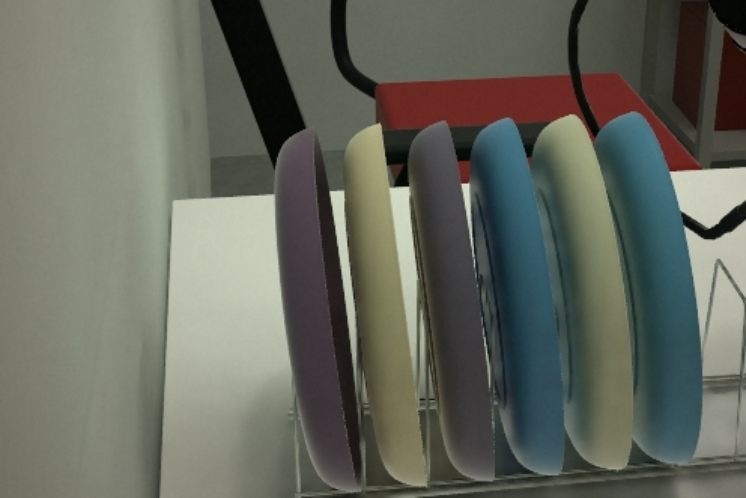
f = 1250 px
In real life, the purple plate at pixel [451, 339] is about 18 centimeters long.
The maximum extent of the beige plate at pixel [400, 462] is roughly 18 centimeters.
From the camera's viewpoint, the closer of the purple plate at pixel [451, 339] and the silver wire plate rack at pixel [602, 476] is the purple plate.
